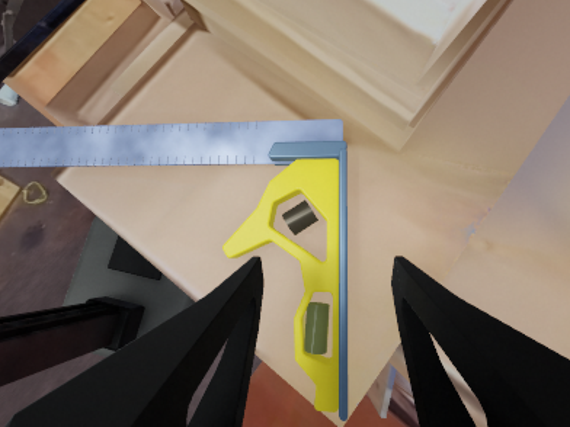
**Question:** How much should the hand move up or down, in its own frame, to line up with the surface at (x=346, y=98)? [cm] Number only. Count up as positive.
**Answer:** 5.0

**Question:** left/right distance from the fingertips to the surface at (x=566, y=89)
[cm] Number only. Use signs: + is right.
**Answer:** 13.5

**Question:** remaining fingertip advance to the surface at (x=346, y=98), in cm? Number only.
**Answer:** 7.0

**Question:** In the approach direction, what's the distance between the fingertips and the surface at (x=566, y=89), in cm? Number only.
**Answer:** 9.7

